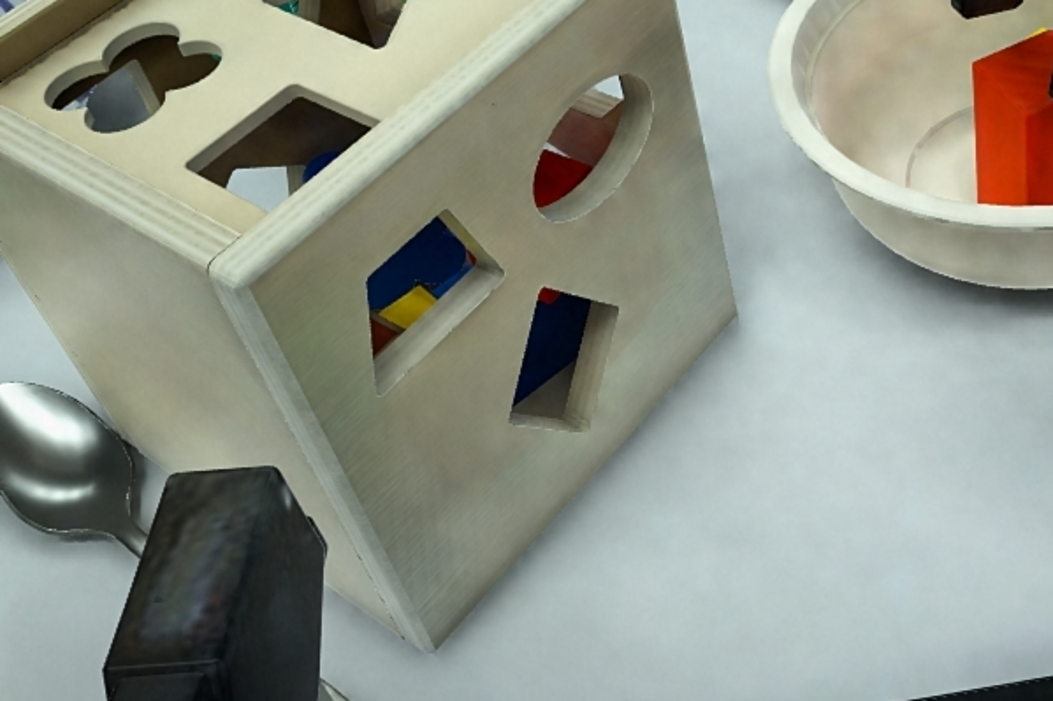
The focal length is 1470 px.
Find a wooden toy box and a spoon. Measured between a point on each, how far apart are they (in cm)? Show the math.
Wooden toy box: pixel (464, 494), depth ≈ 37.2 cm
Spoon: pixel (76, 478), depth ≈ 44.6 cm
Difference in the image plane ≈ 13.0 cm
Depth difference = 44.6 - 37.2 = 7.4 cm
Distance = √(difference in the image plane² + depth difference²) = √(13.0² + 7.4²) = 15.0 cm
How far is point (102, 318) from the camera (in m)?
0.38
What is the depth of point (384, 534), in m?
0.35
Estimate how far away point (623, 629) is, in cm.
38.0
